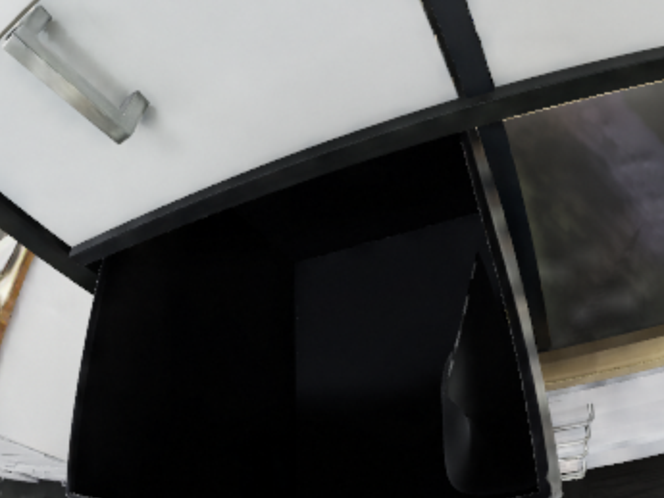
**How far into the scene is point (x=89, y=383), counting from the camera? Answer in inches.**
It's 13.4 inches away.

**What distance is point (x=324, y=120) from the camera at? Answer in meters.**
I'd say 0.272 meters.

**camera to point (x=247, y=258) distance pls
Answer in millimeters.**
It's roughly 607 millimeters from the lens.

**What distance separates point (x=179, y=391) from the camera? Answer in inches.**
Its depth is about 16.9 inches.

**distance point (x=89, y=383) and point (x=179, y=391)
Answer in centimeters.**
That's roughly 10.5 centimeters.

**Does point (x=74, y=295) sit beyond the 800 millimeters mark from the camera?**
Yes

